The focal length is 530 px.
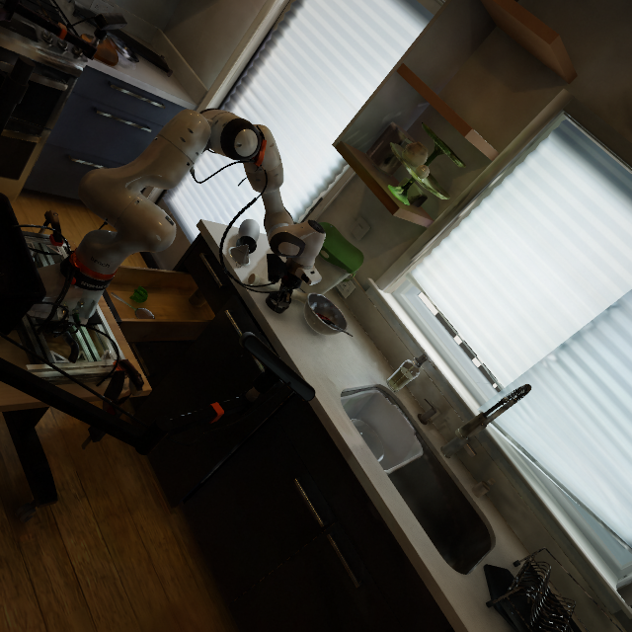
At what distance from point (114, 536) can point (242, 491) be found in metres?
0.51

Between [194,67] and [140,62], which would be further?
[194,67]

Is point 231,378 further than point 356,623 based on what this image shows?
Yes

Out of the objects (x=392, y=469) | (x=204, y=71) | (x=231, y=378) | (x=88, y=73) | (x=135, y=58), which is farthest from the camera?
(x=204, y=71)

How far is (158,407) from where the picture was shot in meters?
2.10

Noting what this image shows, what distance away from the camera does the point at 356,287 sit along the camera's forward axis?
2343mm

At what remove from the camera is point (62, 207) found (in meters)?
3.08

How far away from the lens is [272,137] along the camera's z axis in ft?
4.75

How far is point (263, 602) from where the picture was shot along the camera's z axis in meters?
1.82

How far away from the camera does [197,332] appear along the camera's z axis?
78.89 inches

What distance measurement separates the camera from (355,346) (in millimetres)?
2148

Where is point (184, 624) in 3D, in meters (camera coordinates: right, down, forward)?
(-0.466, 1.091, 1.873)

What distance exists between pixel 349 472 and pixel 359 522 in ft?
0.49

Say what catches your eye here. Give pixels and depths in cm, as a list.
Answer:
- dish rack [520, 611]: 155.2 cm
- cabinet door [285, 497]: 177.7 cm

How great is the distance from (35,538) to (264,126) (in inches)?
59.37

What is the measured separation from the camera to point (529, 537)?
1.90 metres

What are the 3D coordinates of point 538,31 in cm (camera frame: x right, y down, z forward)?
(69.0, -88.3, 164.1)

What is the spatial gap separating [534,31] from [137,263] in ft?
7.86
